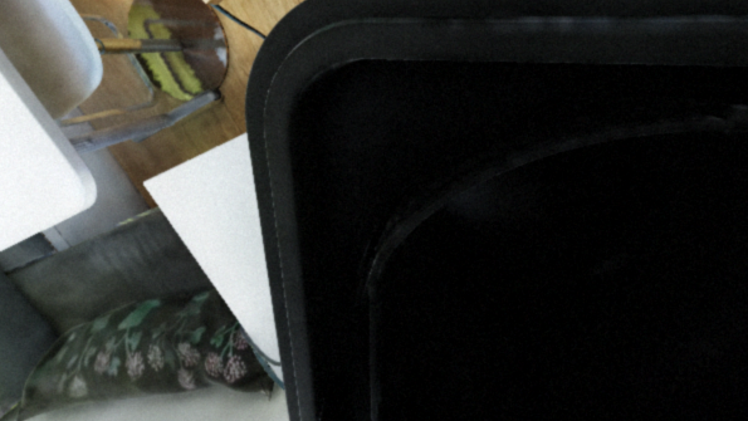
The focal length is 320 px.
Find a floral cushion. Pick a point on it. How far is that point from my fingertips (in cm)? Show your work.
Where the fingertips would meet: at (377, 397), depth ≈ 9.2 cm
Floral cushion: at (125, 349), depth ≈ 105.9 cm
Forward = object depth - fingertip depth = 105.9 - 9.2 = 96.7 cm
Right of the fingertips ≈ -84.2 cm
Down from the fingertips ≈ 54.2 cm
Distance = √(forward² + right² + down²) = √(96.7² + (-84.2)² + 54.2²) = 139.2 cm
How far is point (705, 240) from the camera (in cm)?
12.7
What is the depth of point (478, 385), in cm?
13.5
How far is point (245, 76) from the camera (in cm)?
141.8
